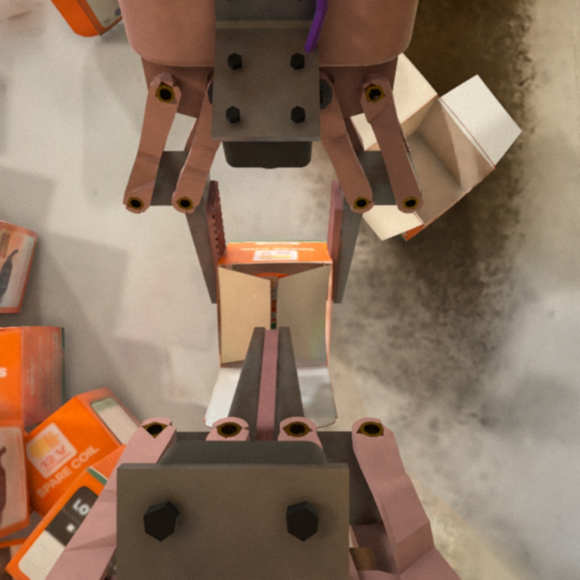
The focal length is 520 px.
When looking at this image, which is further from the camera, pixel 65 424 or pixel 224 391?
pixel 65 424

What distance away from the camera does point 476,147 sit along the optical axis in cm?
26.6

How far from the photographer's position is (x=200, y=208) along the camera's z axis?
20.3 centimetres

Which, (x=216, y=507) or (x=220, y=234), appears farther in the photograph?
(x=220, y=234)

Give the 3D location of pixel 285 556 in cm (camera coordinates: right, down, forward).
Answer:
(0.0, 3.1, 6.0)

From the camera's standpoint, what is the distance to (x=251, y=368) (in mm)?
164

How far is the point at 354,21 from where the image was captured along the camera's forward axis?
0.141m

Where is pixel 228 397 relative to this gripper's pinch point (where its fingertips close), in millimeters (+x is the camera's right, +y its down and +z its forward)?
(-18, 19, 13)

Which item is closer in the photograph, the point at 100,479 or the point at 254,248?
the point at 100,479

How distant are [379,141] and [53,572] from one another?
0.148 meters

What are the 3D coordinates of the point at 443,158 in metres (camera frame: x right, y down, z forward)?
(0.091, -0.078, 0.309)

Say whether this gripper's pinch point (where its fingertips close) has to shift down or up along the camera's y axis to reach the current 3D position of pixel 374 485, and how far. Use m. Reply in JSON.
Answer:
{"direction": "down", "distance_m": 0.018}

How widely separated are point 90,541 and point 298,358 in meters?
0.151

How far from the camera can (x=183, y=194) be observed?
191 millimetres

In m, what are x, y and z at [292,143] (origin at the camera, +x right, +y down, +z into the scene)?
(0.001, -0.038, 0.134)

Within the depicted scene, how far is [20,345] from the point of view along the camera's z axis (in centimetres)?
25.6

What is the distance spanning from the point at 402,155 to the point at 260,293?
8.2 cm

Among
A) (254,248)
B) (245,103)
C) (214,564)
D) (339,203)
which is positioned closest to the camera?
(214,564)

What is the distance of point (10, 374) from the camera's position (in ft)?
0.834

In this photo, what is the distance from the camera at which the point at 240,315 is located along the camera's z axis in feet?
0.739

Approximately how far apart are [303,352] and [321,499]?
0.172m

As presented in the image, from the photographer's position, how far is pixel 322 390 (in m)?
0.211

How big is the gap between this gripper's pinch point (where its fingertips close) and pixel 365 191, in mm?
69

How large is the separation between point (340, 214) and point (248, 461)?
0.150 m

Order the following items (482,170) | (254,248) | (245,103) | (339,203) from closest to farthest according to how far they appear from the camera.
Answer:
(245,103) < (339,203) < (254,248) < (482,170)

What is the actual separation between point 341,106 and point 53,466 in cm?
21.1

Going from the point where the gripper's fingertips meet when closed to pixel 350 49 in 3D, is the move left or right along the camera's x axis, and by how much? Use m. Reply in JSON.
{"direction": "right", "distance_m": 0.024}
